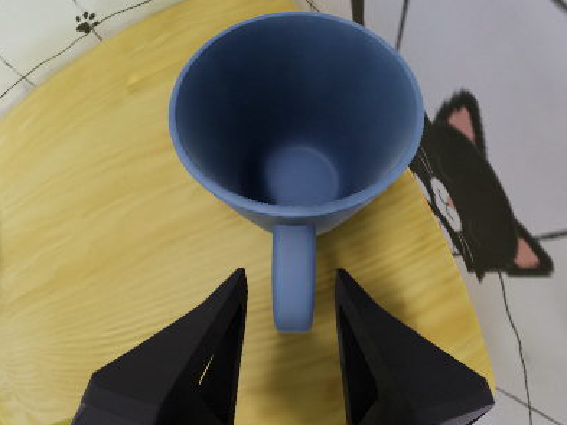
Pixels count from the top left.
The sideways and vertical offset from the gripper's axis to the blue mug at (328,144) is 24 millimeters right and 30 millimeters up.
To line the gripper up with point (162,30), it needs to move 145 millimeters left.
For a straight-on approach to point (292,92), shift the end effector 0 millimeters right and 67 millimeters up.
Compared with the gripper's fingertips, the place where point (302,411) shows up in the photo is lower.
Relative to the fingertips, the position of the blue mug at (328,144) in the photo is higher.
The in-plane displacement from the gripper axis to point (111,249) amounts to 135 millimeters left and 32 millimeters down.
